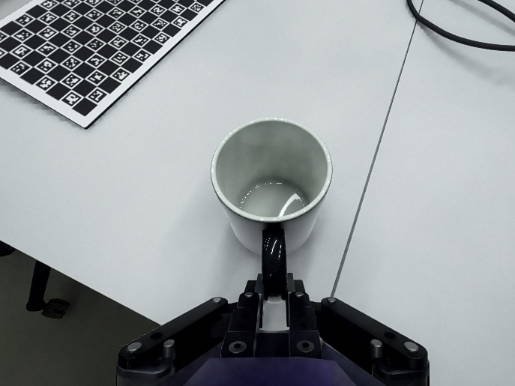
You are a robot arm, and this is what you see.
lens-to-checkered calibration board at column 77, row 50 distance (millimeters): 340
sideways and up-down end effector shift to the checkered calibration board at column 77, row 50 (millimeters; use signs: + is right and up): -258, 246
